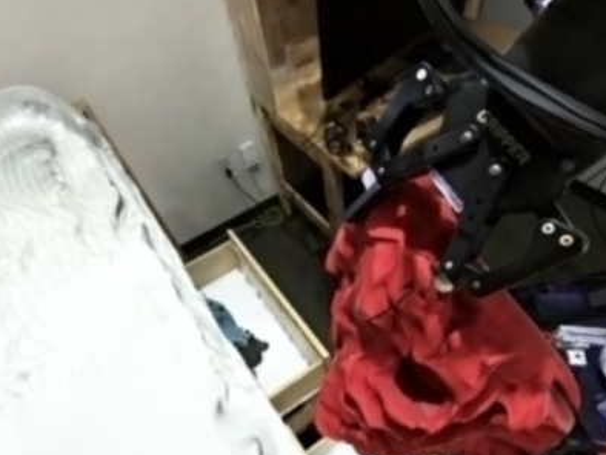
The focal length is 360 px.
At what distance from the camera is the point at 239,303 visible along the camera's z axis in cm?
127.8

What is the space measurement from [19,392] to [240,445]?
0.337 metres

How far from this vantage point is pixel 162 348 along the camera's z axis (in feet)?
1.725

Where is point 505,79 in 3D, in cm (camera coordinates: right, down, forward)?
(7.6, -5.1, 14.7)

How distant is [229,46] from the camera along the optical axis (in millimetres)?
1813

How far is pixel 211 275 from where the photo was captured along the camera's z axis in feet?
4.422

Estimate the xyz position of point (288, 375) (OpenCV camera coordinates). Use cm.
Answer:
(-4.5, 48.1, 105.5)

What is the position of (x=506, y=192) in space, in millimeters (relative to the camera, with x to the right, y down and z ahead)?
(110, -14, 200)

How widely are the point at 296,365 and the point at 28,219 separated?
30.53 inches

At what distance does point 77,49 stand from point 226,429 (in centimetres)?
158.1

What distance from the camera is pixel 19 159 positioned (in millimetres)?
929

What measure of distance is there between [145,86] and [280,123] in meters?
0.596

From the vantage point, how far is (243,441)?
42.6cm

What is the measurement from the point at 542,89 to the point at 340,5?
4.467 feet

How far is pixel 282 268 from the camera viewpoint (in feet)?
6.867

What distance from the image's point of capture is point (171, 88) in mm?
1759

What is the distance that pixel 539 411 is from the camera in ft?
0.728

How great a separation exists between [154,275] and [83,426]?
27.1 centimetres
